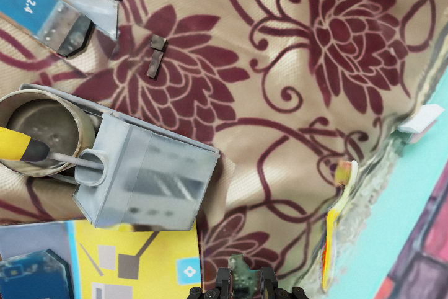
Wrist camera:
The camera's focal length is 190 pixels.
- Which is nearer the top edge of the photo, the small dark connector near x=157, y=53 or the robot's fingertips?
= The small dark connector near x=157, y=53.
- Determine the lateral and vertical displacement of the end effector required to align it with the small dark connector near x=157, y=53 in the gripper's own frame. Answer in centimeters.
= left by 8.3, up by 18.9
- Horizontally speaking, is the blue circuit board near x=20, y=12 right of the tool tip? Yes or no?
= No.
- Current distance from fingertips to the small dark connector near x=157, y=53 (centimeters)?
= 21.0
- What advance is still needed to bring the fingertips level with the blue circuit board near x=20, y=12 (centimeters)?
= 2.1
